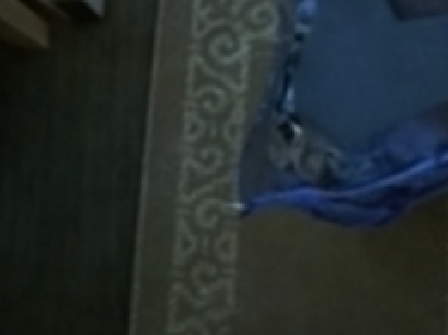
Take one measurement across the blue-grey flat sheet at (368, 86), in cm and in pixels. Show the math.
Real size ≈ 19.4 cm
Edges: (355, 144), (389, 3)
Size in the image = √((389 − 355)² + (144 − 3)²) = 145 px
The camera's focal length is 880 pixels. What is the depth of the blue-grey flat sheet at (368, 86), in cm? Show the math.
Distance from the camera = focal length × real size / size in the image = 880 × 19.4 / 145 = 117.7 cm
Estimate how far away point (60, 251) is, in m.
1.68
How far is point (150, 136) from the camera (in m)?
1.69
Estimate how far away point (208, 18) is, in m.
1.72
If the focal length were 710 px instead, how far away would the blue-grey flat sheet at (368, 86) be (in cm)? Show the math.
Distance from the camera = focal length × real size / size in the image = 710 × 19.4 / 145 = 95.0 cm
